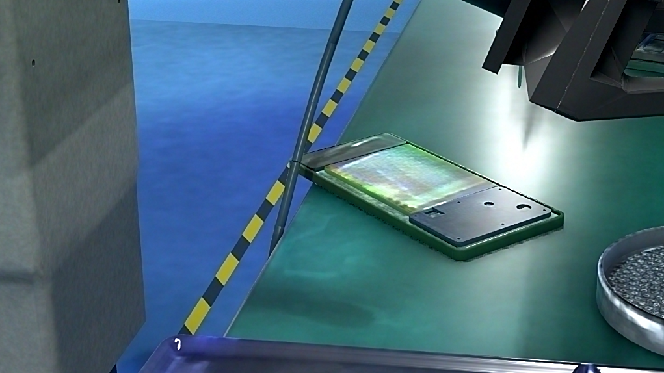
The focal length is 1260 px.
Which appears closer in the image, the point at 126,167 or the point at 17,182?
the point at 17,182

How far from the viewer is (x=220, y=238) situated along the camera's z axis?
2405 millimetres

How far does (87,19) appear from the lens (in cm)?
79.4

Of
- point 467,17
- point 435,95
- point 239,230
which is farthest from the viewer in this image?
point 239,230

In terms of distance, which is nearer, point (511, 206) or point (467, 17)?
point (511, 206)

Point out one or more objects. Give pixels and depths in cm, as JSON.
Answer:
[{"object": "dark screwdriver cord", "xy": [348, 3], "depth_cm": 70.9}]

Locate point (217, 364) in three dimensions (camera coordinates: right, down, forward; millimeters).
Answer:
(-48, 74, 527)

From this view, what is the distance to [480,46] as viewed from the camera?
1037 mm

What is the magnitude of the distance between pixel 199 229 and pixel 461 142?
1.651 metres

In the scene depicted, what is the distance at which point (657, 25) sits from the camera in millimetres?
499

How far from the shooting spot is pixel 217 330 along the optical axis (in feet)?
6.824

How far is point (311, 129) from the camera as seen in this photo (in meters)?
2.946

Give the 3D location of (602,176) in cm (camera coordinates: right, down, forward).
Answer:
(16.7, -0.6, 77.9)

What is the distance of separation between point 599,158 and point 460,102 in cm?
13.6

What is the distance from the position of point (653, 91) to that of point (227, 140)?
250.9 centimetres

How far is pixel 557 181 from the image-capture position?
77.3 cm

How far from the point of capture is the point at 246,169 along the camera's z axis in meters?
2.726
